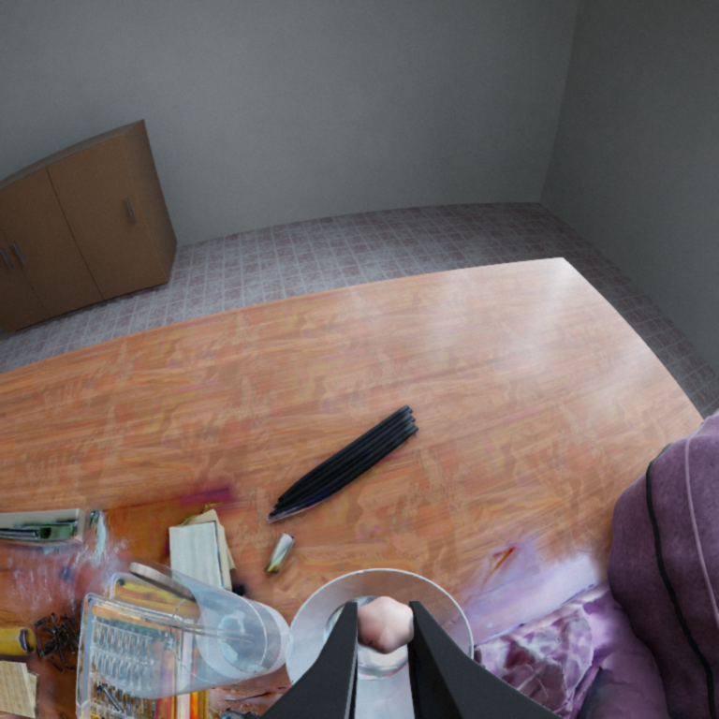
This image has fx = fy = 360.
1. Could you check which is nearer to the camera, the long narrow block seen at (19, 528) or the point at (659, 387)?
the long narrow block seen at (19, 528)
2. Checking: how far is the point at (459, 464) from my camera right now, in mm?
307 mm
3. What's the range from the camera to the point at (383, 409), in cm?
34.8 cm
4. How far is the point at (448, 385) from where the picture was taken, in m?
0.367 m
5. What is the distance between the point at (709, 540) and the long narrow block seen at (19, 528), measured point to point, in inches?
21.7 in
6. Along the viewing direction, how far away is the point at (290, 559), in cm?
25.2 cm
